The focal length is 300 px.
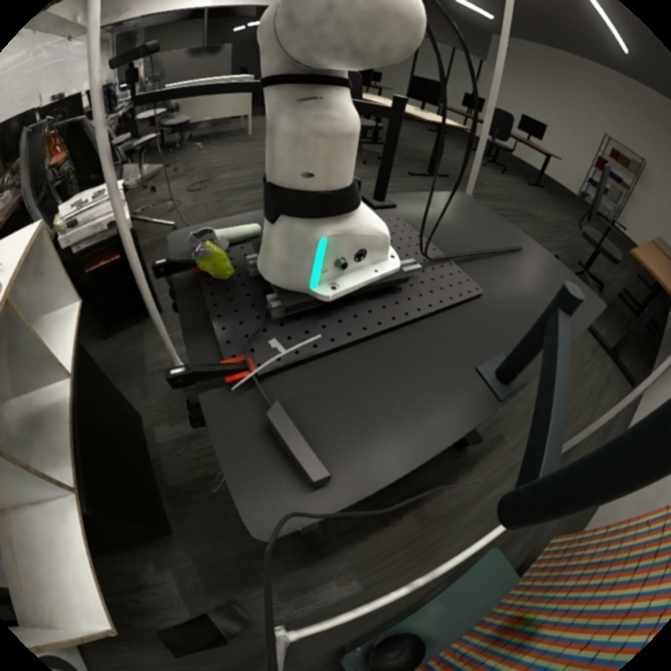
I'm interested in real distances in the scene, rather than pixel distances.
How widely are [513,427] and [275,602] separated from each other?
4.041 ft

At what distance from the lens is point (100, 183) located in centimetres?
125.5

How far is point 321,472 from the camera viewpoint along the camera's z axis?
27.2cm

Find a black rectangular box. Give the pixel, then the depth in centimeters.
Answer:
(300, 451), 28.3 centimeters

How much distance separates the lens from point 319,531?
0.80 meters

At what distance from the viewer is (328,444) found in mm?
318

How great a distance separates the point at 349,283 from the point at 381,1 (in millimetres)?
340

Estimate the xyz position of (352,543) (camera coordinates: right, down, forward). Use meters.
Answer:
(0.058, 0.715, 0.867)

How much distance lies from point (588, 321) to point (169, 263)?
86.7 centimetres

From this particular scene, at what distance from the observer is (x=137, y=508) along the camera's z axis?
25.17 inches

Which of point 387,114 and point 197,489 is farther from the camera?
point 197,489

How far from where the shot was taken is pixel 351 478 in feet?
0.97

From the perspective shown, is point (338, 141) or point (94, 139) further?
point (94, 139)

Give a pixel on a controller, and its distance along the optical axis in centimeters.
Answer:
(220, 240), 49.3 centimeters

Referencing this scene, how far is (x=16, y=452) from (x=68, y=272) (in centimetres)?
83.0

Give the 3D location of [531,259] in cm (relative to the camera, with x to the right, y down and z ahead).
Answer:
(51.4, -19.8, 66.1)

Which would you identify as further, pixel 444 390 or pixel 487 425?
pixel 487 425

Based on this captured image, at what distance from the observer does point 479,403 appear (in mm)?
371

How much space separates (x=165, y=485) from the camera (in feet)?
2.95
